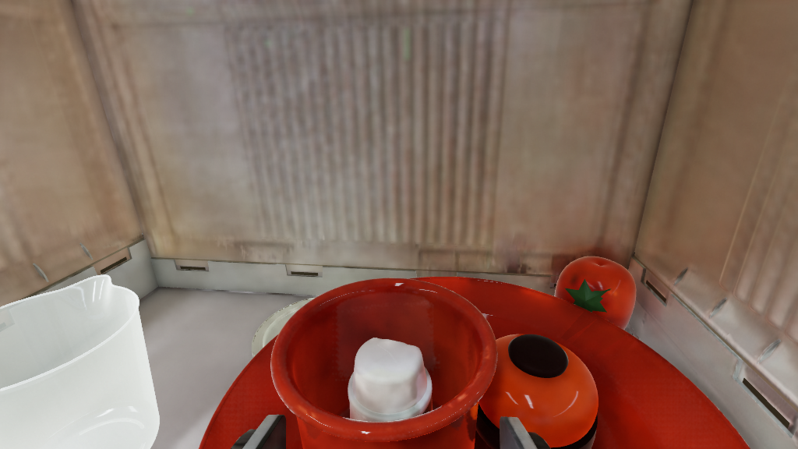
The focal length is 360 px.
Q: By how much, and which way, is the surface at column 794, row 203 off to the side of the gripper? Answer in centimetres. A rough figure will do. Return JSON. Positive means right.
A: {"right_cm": 19}
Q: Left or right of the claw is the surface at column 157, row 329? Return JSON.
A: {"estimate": "left"}
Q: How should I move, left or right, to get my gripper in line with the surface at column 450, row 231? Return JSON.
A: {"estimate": "right"}
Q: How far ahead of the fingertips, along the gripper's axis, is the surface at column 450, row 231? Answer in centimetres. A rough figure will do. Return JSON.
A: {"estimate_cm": 16}
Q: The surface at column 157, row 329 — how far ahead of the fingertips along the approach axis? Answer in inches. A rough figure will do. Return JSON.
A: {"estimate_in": 6}
